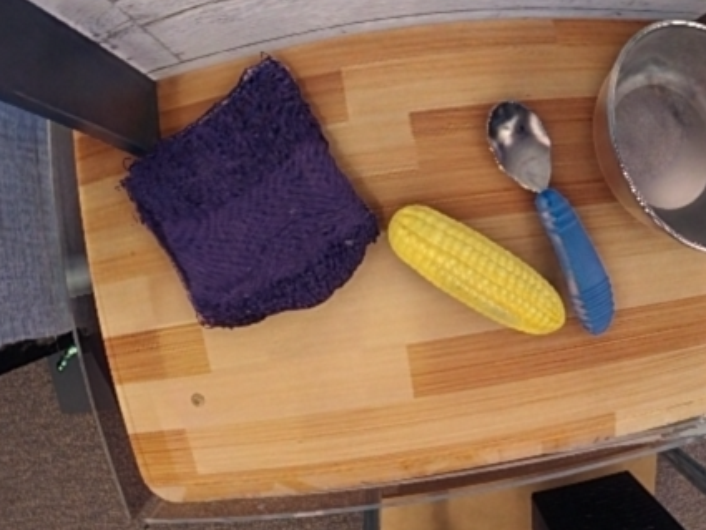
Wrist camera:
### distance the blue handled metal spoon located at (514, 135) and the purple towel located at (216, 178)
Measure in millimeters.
150 mm.

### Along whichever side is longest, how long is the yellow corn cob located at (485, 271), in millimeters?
94 mm.

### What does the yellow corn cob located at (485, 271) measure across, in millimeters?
32 mm.

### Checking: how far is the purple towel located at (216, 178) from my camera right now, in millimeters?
221 mm.

